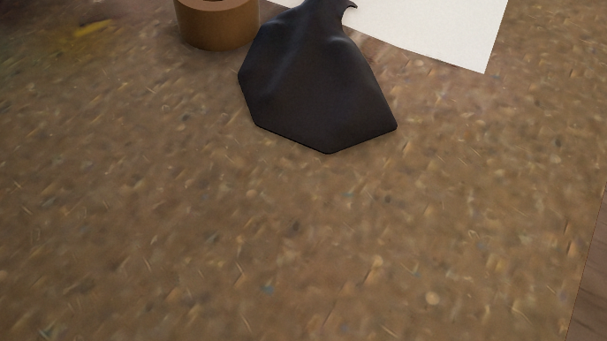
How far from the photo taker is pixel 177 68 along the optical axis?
1.542 feet

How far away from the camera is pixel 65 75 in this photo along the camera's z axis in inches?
18.06

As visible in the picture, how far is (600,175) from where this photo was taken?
41.1cm

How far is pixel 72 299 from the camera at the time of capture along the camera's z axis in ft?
1.082

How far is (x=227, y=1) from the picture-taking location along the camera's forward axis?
45.7 cm

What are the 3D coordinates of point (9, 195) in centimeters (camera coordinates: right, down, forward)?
(-23.1, 2.0, 37.7)

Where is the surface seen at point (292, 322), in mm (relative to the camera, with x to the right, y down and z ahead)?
(-7, 102, 327)

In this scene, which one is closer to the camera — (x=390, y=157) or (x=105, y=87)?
(x=390, y=157)

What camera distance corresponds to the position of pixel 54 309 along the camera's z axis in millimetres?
325

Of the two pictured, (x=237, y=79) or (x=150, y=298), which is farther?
(x=237, y=79)

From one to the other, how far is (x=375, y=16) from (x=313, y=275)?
312 mm

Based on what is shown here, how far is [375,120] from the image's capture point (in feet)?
1.405

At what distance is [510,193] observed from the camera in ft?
1.299

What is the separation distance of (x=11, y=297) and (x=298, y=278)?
19.7 cm

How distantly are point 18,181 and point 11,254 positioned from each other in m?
0.067

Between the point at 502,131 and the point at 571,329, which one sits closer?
the point at 502,131

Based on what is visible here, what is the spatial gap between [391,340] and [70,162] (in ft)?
0.945
